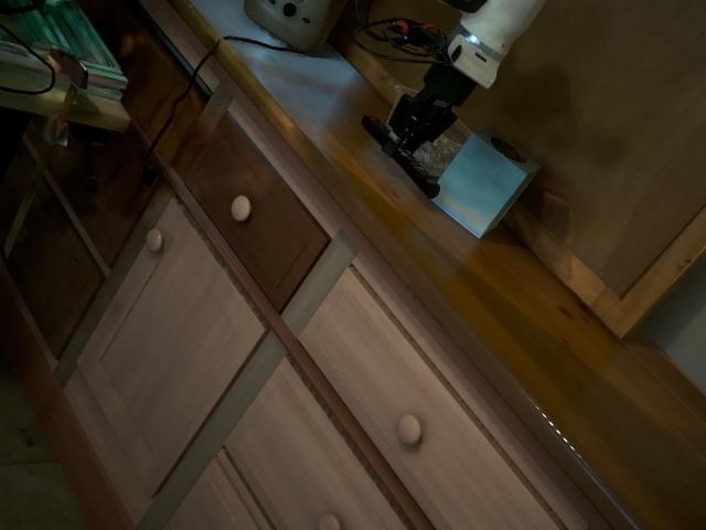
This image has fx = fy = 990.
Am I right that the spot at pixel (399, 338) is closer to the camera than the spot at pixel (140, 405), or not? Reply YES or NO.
YES.
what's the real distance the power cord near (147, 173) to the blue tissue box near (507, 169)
Roughly 0.64 m.
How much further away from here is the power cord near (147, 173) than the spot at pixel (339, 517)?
Roughly 0.28 m.
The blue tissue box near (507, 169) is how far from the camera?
Roughly 1.55 m.
